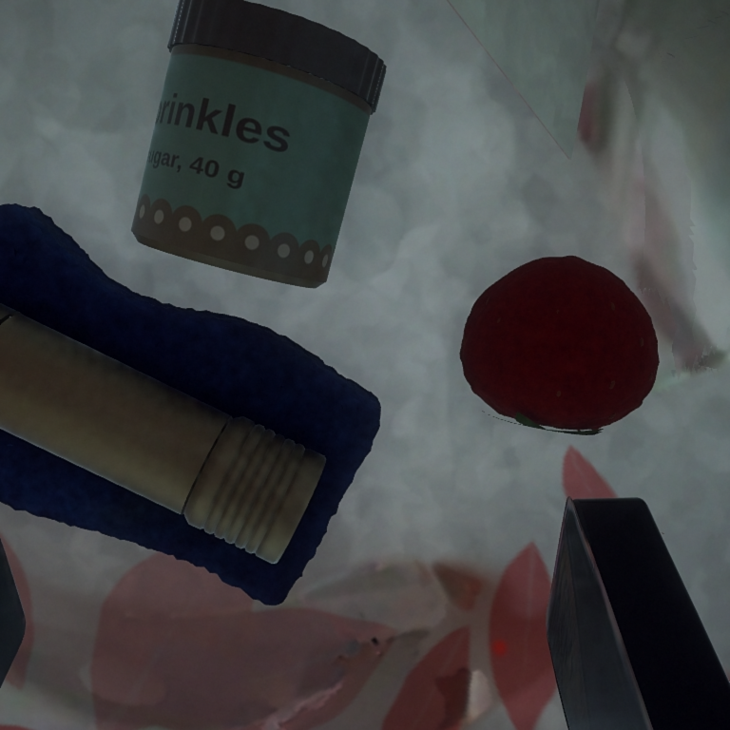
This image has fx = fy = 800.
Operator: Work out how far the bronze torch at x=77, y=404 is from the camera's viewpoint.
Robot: 17.2 cm.
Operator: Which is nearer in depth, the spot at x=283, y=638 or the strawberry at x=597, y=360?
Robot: It looks like the strawberry at x=597, y=360 is nearer.
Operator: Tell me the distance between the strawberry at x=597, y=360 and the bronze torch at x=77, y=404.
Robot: I get 11.2 cm.
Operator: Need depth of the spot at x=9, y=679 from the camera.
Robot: I'd estimate 22.5 cm.
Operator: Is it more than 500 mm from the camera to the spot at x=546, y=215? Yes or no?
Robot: No
